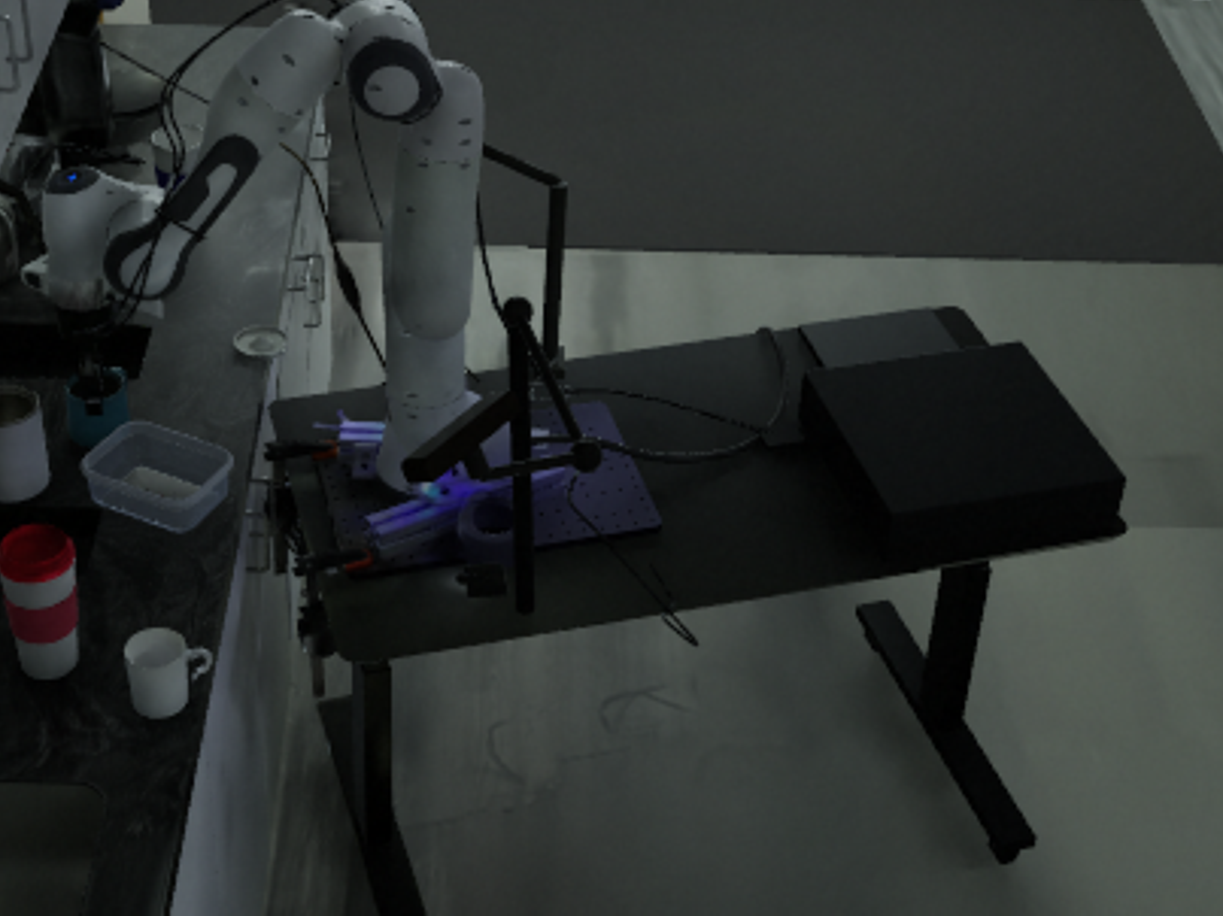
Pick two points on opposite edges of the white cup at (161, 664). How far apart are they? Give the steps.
Actual size: about 10.3 cm
Edge pixels: (133, 708), (181, 634)
Apparent size = sqrt((181 - 133)^2 + (708 - 634)^2) = 88 px
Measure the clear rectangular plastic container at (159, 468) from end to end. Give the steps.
Actual size: about 19.2 cm
Edge pixels: (88, 452), (224, 497)
Apparent size = sqrt((224 - 88)^2 + (497 - 452)^2) = 143 px
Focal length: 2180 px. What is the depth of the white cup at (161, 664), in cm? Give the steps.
Distance from the camera = focal length * actual size / apparent size = 2180 * 10.3 / 88 = 255.2 cm
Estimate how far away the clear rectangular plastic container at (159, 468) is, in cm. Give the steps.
Distance from the camera = focal length * actual size / apparent size = 2180 * 19.2 / 143 = 292.7 cm
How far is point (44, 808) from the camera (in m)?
2.523
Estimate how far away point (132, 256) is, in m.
2.720
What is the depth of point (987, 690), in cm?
394.7
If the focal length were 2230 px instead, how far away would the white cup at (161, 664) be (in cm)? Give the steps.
Distance from the camera = focal length * actual size / apparent size = 2230 * 10.3 / 88 = 261.0 cm
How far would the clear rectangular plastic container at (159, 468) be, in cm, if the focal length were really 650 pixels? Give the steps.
Distance from the camera = focal length * actual size / apparent size = 650 * 19.2 / 143 = 87.3 cm
